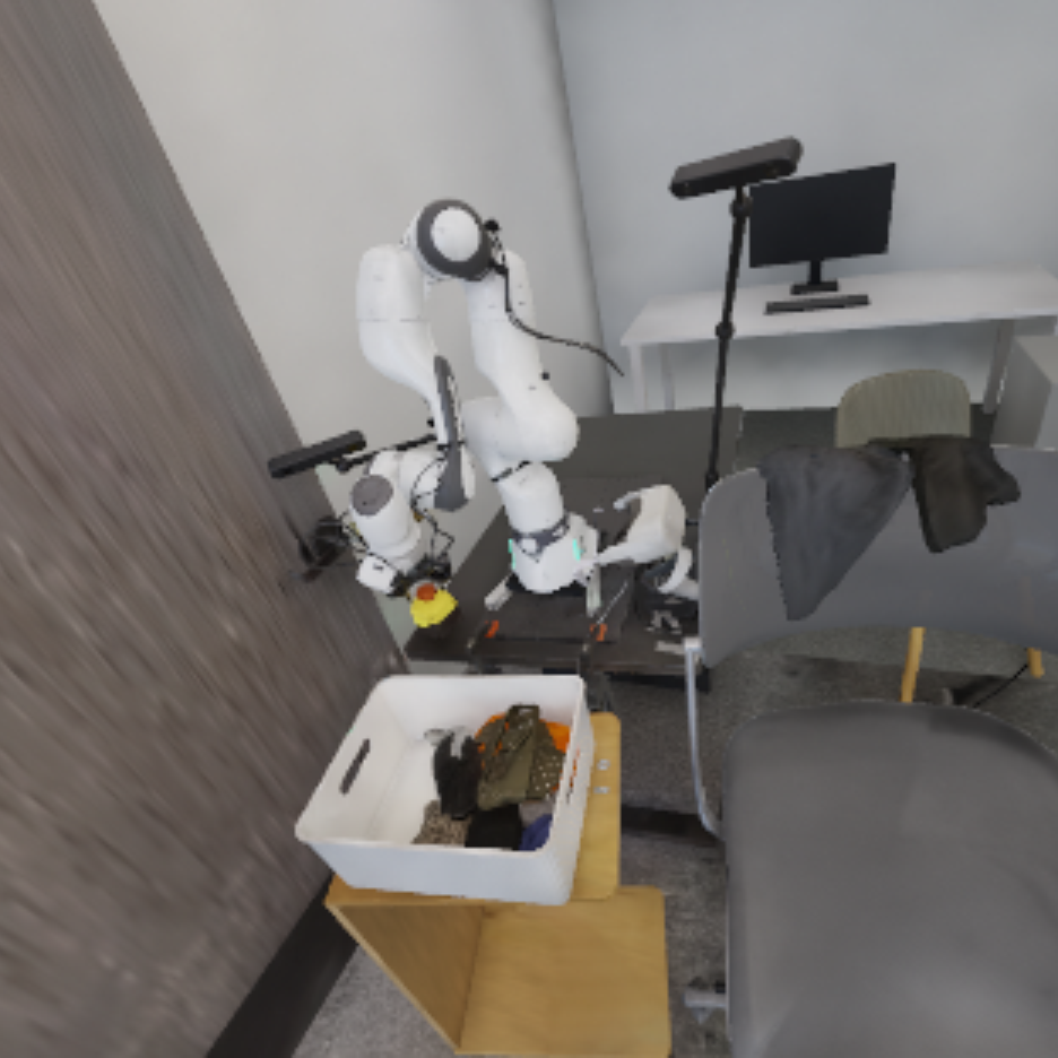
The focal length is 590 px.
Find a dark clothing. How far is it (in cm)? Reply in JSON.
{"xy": [951, 479], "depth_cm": 73.0}
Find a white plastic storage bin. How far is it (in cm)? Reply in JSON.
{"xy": [354, 825], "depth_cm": 94.7}
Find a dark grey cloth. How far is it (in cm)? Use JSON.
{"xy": [829, 490], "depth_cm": 76.7}
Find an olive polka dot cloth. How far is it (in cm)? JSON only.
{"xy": [510, 764], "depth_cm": 89.9}
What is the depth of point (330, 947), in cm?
136.8
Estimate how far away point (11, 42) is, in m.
0.748
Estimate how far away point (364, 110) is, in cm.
160.9
